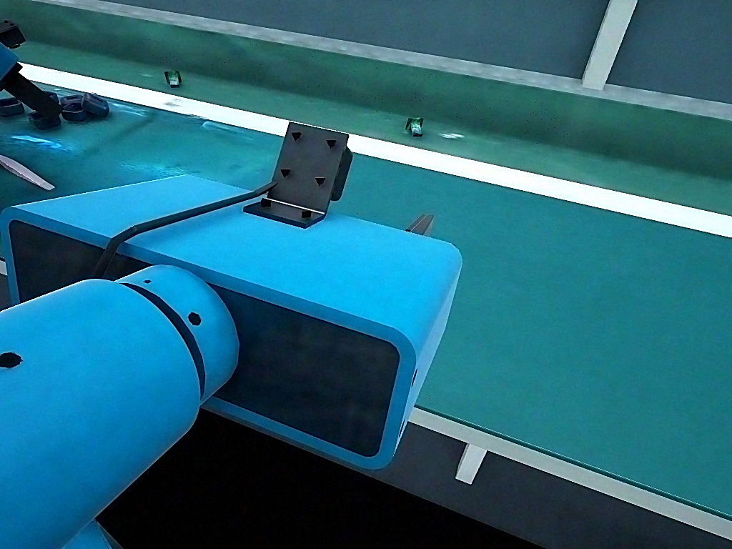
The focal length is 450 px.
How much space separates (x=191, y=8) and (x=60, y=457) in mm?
1156

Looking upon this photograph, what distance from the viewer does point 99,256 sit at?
13.8 cm

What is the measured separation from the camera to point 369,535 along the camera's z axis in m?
0.918

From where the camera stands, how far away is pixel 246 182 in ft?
1.704

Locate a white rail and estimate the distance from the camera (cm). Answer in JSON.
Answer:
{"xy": [389, 150], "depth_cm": 58.3}

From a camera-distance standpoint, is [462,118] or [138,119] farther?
[462,118]

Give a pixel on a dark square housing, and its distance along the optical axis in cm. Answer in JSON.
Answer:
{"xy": [99, 103], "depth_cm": 61.0}

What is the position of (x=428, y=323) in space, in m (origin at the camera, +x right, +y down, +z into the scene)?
(0.017, 0.014, 0.126)

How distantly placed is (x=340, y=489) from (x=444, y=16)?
97.1cm

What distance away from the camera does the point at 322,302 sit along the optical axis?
11.8 cm

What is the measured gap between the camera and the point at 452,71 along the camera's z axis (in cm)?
83.1

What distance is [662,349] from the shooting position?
36.4 cm

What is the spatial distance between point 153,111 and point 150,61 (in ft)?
0.791

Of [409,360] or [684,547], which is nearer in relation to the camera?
[409,360]

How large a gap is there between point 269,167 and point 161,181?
0.361m

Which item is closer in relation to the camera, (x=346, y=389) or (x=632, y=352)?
(x=346, y=389)

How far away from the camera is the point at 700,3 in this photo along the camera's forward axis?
0.688m

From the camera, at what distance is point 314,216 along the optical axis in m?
0.179

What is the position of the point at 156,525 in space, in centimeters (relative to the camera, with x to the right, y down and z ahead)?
(-42.3, 50.8, 91.5)
